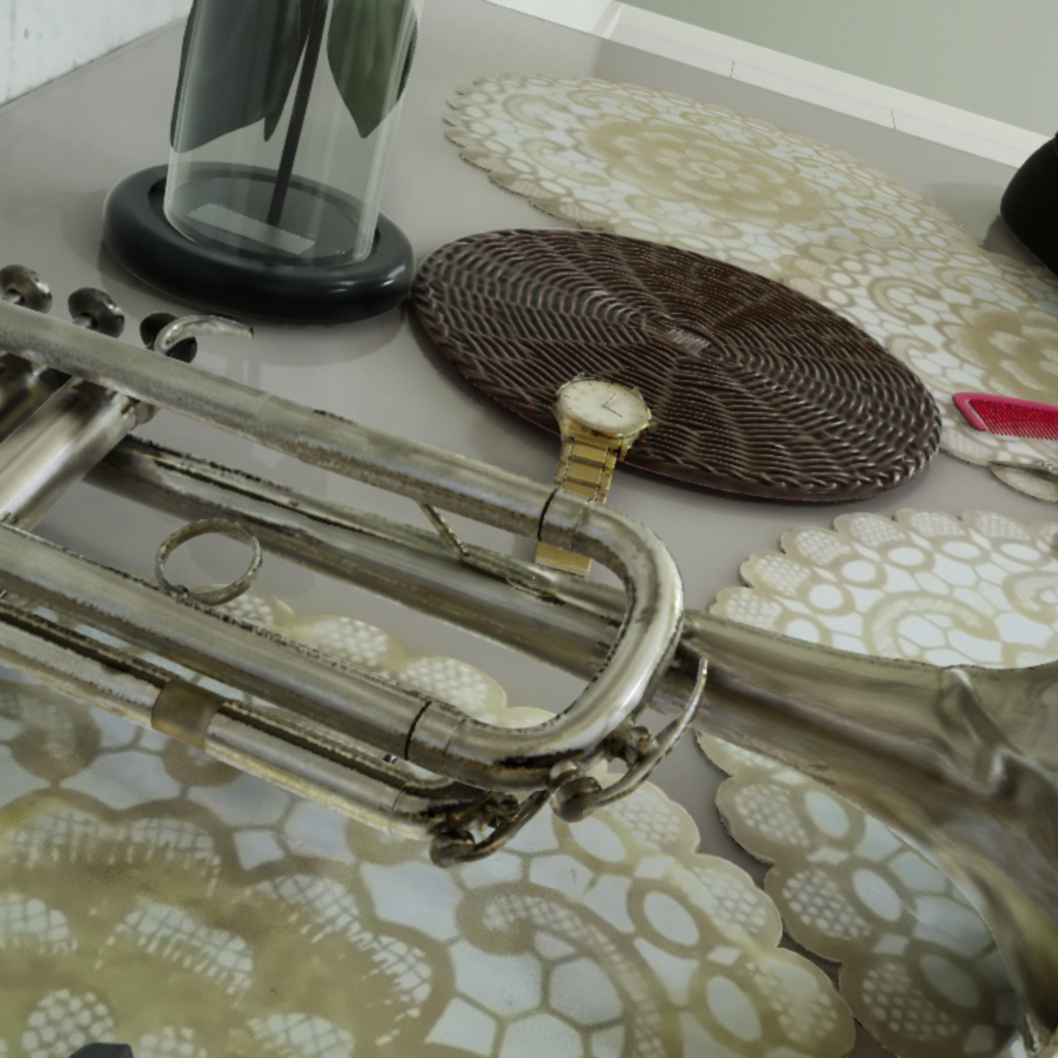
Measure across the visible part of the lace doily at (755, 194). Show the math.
Real span ≈ 32.8 cm
Edges: (445, 112), (943, 245)
Span in the image = √((943 − 445)² + (245 − 112)²) = 515 px
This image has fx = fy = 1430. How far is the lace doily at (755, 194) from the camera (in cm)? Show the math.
Depth = focal length × real span ÷ span in the image = 1430 × 32.8 ÷ 515 = 91.1 cm
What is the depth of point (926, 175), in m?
1.073
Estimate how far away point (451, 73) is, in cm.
95.9
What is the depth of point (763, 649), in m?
0.356
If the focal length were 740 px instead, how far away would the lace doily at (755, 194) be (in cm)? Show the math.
Depth = focal length × real span ÷ span in the image = 740 × 32.8 ÷ 515 = 47.1 cm
